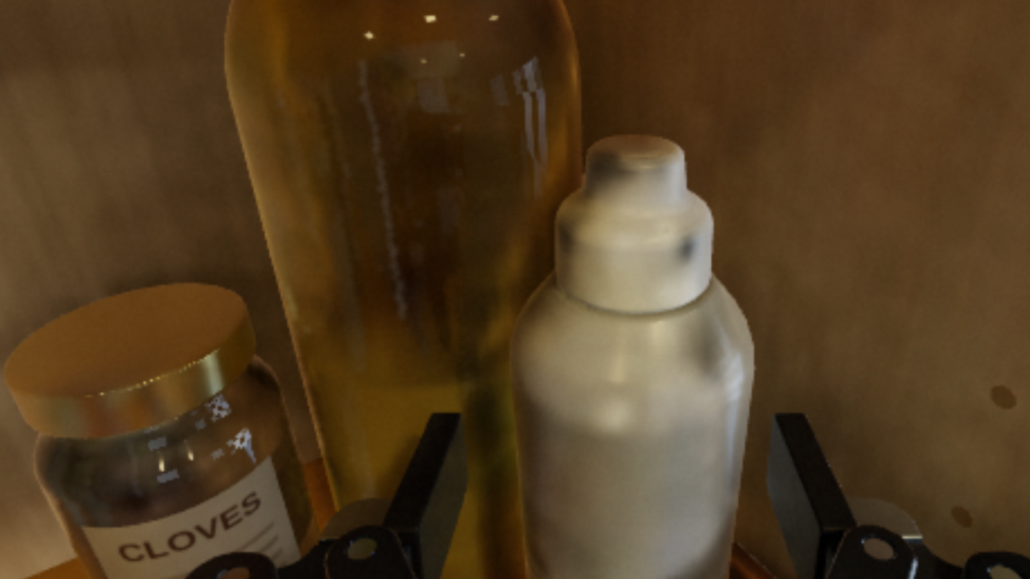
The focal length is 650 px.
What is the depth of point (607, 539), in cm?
14.2
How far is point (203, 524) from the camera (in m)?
0.177
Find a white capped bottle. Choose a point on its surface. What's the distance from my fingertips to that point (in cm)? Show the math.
Where the fingertips would meet: pixel (618, 426), depth ~ 16.4 cm
White capped bottle: pixel (649, 535), depth ~ 14.1 cm
Forward = object depth - fingertip depth = 14.1 - 16.4 = -2.3 cm
Right of the fingertips ~ 0.7 cm
Down from the fingertips ~ 1.7 cm
Straight-line distance = sqrt(forward**2 + right**2 + down**2) = sqrt((-2.3)**2 + 0.7**2 + 1.7**2) = 2.9 cm
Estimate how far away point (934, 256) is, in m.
0.127
